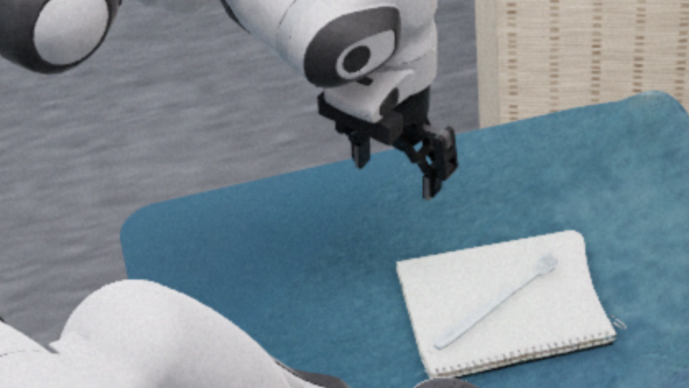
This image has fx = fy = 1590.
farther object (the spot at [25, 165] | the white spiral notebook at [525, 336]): the spot at [25, 165]
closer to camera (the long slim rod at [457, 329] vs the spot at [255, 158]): the long slim rod at [457, 329]
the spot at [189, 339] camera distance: 0.98 m
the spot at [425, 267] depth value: 1.84 m
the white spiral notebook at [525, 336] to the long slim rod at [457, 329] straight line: 0.07 m
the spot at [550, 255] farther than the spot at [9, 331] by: 0.85 m
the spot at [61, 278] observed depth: 2.91 m
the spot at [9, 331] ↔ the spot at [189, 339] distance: 0.11 m
